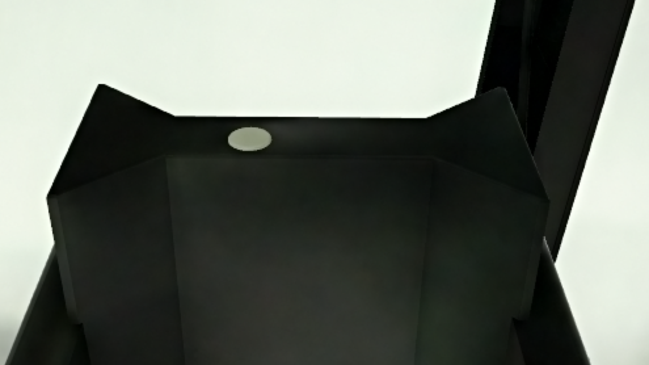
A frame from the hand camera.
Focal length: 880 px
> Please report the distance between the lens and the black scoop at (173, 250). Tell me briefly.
3 in.
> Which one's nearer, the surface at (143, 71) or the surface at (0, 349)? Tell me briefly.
The surface at (143, 71), I think.
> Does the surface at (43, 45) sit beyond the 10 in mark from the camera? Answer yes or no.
no
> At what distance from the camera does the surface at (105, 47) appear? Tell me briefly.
7 in or so.
